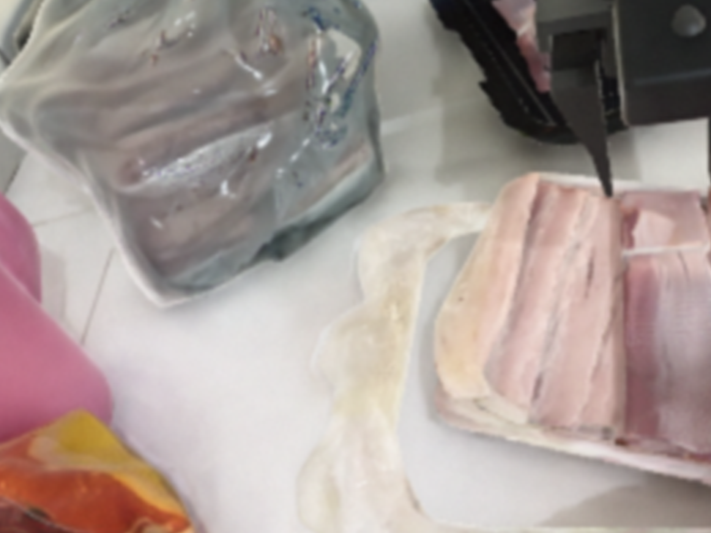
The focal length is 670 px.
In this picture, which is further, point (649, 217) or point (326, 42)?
point (326, 42)

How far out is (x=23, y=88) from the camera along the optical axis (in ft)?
1.462

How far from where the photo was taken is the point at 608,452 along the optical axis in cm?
27.4

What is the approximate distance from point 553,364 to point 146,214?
248 millimetres

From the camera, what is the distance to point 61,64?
45.8 centimetres

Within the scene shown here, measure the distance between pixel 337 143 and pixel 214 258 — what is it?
0.344 ft

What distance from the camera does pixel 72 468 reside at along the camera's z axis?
28.7cm

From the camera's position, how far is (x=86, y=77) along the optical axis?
441 mm

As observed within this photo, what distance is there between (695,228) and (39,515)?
31.8cm

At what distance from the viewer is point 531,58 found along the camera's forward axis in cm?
51.1

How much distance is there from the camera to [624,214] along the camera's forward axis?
1.143 ft

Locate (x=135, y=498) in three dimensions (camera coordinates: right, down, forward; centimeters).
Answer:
(-8.8, 9.5, 28.1)

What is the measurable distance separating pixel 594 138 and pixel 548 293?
0.082 metres

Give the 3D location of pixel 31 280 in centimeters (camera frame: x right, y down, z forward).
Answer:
(-19.5, 0.9, 43.3)

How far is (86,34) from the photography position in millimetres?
457

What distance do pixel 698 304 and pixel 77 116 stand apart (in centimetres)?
36.0

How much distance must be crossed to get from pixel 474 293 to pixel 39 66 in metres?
0.330

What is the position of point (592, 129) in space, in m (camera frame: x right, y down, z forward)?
(0.107, -0.062, 0.295)

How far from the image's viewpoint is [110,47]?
0.449 metres
